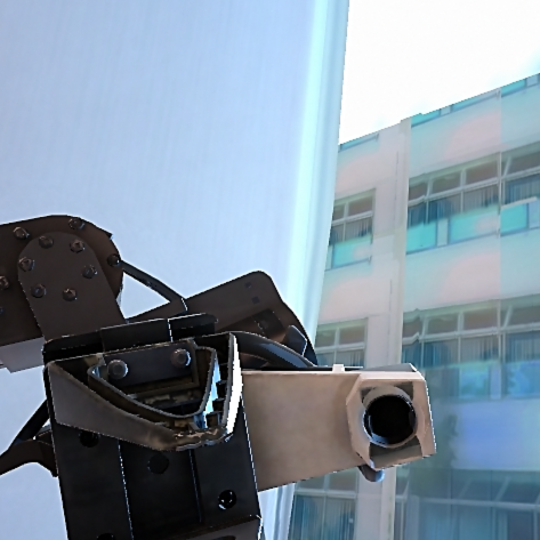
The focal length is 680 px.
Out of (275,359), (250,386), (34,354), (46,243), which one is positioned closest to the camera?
(250,386)

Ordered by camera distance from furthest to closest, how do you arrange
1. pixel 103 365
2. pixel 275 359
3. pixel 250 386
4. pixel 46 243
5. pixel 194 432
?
pixel 46 243 → pixel 275 359 → pixel 250 386 → pixel 103 365 → pixel 194 432

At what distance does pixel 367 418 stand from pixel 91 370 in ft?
0.336

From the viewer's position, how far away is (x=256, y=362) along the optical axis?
0.330 meters

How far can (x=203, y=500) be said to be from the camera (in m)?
0.236

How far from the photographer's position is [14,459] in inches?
10.72

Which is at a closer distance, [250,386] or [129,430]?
[129,430]

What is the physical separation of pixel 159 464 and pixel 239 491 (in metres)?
0.030

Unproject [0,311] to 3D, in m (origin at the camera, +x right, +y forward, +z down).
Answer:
(-0.120, 0.304, 0.018)

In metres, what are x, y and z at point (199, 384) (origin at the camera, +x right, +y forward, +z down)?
(-0.023, 0.223, 0.038)

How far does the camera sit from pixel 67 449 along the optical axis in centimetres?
22.2

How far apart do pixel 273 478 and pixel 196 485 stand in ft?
0.123

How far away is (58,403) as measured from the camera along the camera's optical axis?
21.2 cm

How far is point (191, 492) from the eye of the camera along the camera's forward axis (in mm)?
243

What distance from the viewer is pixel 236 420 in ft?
0.794

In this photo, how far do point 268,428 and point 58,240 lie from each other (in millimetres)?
132

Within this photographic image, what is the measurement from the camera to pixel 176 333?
0.260 m

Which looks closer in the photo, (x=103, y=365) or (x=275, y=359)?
(x=103, y=365)

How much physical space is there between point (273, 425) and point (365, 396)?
0.038 meters

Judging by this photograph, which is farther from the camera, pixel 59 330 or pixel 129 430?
pixel 59 330

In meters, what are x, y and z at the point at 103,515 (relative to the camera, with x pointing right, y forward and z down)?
(-0.056, 0.224, 0.082)

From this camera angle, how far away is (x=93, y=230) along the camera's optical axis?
327 mm

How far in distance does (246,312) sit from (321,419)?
0.099m
